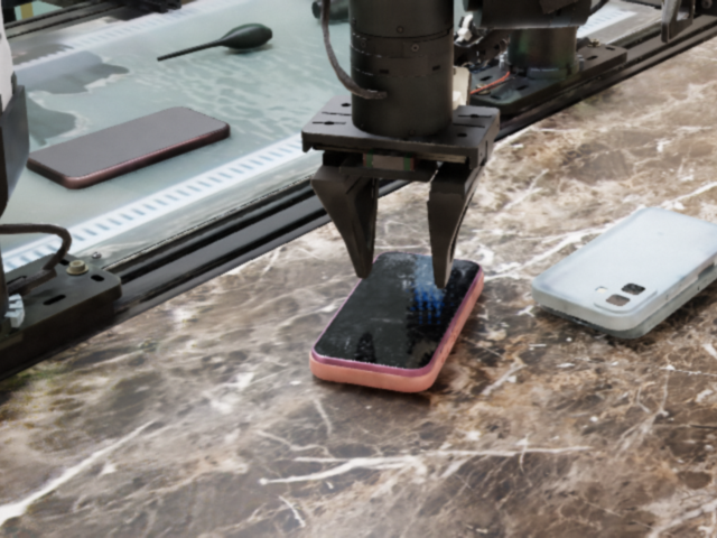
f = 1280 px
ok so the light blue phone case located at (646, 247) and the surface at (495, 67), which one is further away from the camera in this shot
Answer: surface at (495, 67)
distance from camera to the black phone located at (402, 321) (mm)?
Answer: 768
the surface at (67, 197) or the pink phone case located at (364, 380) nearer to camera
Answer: pink phone case located at (364, 380)
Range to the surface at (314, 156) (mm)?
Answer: 1031
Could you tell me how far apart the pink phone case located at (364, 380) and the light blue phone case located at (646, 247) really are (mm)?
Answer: 230
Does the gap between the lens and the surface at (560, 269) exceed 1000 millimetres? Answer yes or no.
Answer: no
